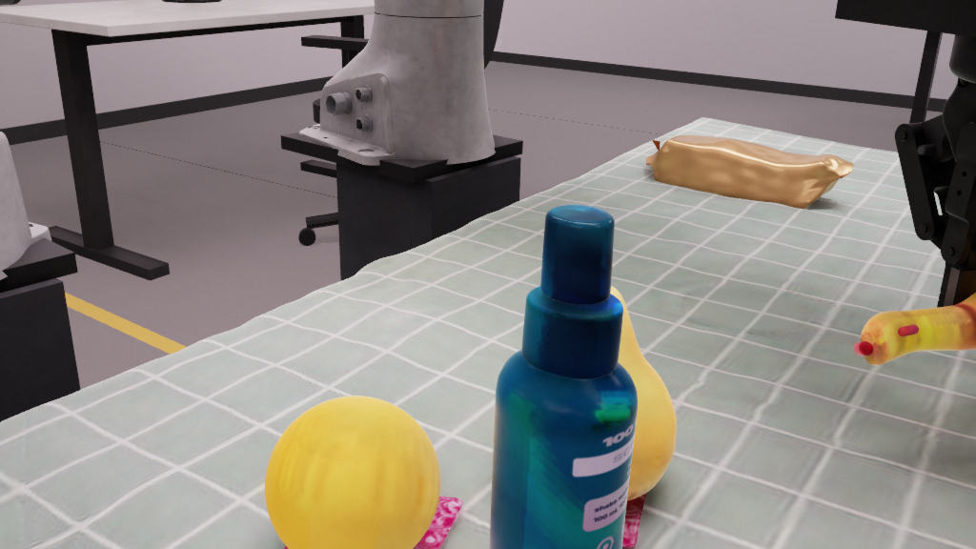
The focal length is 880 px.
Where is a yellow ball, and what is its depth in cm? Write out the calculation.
Pixel: (382, 498)
Edge pixels: (266, 472), (440, 472)
Span in the image = 440 - 266 = 174 px
True span ≈ 6.0 cm
Distance from the camera = focal length * true span / span in the image = 880 * 6.0 / 174 = 30.3 cm
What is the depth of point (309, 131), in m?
0.976
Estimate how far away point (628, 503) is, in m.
0.368
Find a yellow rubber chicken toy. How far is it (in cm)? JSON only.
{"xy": [916, 327], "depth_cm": 40.0}
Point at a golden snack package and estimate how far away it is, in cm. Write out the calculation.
Pixel: (720, 162)
Edge pixels: (653, 155), (834, 184)
Span in the image = sqrt((834 - 653)^2 + (184 - 155)^2) = 183 px
True span ≈ 16.6 cm
Distance from the camera = focal length * true span / span in the image = 880 * 16.6 / 183 = 79.8 cm
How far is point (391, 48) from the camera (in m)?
0.863
